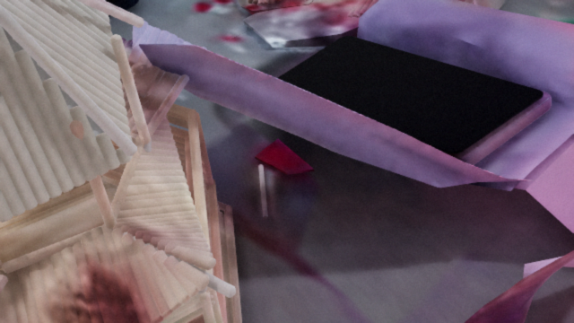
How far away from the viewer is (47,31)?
280 millimetres

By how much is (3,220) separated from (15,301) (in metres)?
0.051

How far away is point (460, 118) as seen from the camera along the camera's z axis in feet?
1.463

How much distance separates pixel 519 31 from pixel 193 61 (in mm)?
229

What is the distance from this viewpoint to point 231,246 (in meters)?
0.434

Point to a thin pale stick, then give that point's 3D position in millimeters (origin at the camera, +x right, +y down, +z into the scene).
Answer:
(263, 197), at (-15, 23, 465)

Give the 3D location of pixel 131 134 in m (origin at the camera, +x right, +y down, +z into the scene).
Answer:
(-0.073, -0.013, 0.353)

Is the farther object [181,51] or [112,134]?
[181,51]

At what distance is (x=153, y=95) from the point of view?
37.5 cm

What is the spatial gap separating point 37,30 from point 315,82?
260 mm

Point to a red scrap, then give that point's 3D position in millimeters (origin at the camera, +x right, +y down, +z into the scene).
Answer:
(288, 165), at (1, 3, 483)

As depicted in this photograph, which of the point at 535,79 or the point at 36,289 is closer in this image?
the point at 36,289

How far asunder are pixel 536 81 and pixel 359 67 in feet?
0.384

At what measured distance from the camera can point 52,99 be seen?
26.9 cm

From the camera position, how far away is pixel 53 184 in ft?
0.889

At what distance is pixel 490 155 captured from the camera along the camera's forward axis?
43.7 centimetres

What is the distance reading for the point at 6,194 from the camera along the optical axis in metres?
0.265

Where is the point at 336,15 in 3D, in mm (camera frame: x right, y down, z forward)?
(38, -111, 570)
